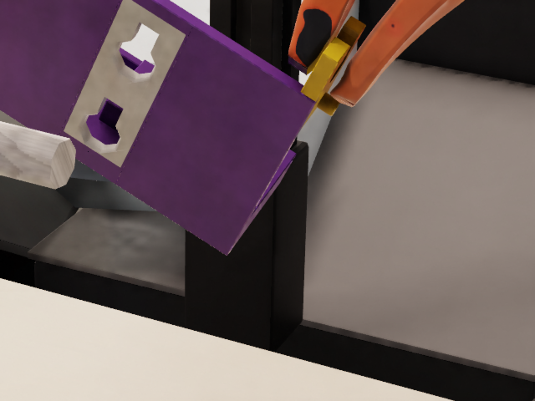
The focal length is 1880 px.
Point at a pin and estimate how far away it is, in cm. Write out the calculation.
Location: (43, 156)
Opposite edges: (28, 182), (40, 131)
Size in the image = √((40 - 28)² + (182 - 131)²) = 52 px
True size ≈ 1.3 cm
Depth = focal length × true size / size in the image = 1880 × 1.3 / 52 = 47.0 cm
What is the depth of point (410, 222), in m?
0.992
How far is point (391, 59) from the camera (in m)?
0.518
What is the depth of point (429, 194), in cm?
102.3
